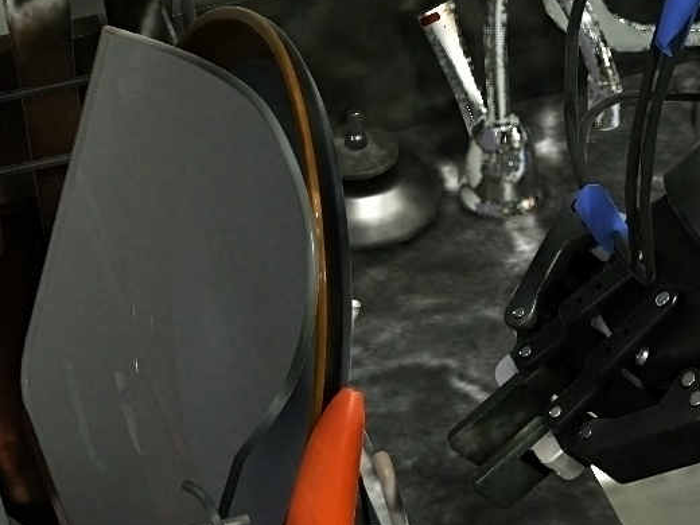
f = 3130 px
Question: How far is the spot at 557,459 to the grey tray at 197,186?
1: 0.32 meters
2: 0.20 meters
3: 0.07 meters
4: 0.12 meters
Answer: 2: 0.20 meters

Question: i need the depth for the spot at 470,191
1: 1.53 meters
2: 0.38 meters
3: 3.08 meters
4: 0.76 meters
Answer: 1: 1.53 meters

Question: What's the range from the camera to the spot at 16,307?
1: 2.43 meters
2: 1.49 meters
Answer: 2: 1.49 meters

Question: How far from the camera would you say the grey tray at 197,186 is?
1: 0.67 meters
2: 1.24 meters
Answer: 2: 1.24 meters

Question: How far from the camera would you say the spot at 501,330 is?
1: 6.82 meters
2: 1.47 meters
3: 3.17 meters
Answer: 2: 1.47 meters

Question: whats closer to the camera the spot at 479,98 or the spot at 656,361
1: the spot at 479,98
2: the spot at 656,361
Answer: 2: the spot at 656,361

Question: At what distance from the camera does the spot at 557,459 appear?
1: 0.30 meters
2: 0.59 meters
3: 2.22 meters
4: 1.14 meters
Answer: 4: 1.14 meters

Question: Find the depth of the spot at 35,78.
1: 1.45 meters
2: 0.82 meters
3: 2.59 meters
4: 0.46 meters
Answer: 1: 1.45 meters

